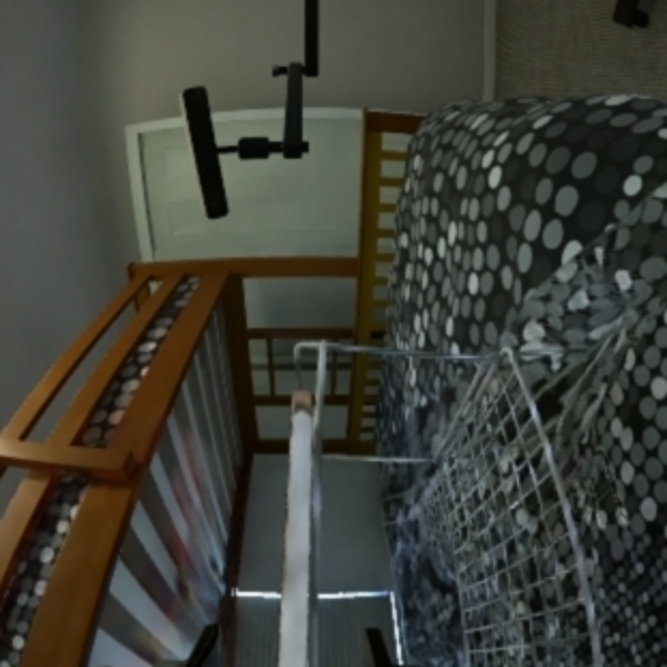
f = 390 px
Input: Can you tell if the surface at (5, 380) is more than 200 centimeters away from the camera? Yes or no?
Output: no
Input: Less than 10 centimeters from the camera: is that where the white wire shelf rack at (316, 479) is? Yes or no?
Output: no
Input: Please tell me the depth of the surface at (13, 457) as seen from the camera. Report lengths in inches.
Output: about 20.9 inches
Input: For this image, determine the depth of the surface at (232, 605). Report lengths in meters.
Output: about 1.198 meters
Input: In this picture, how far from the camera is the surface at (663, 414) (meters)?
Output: about 0.272 meters
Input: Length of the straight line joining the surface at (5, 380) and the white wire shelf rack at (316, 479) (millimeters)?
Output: about 1760 millimeters
